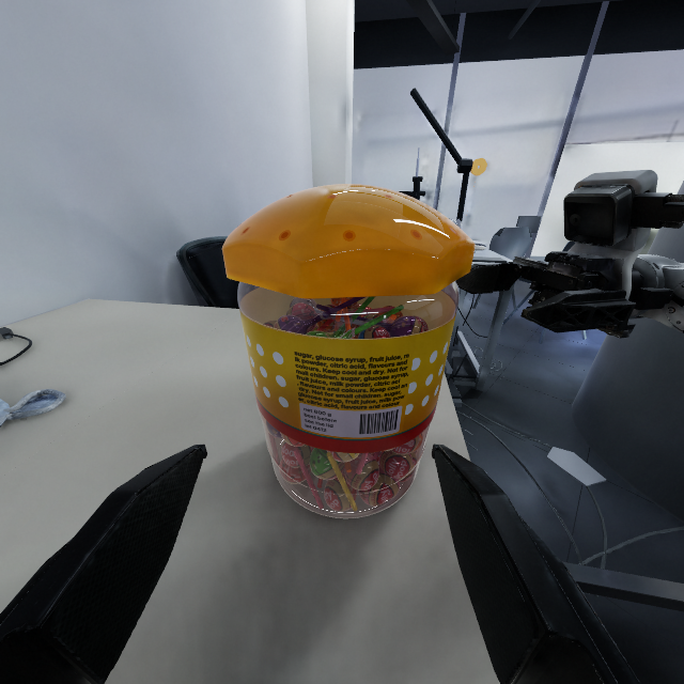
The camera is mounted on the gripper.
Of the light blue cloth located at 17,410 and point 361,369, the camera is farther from the light blue cloth located at 17,410.
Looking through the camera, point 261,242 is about 4.8in away.
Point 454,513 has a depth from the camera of 3.1in.
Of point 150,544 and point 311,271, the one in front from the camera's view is point 150,544.
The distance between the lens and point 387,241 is 4.4in.
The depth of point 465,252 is 5.7in.
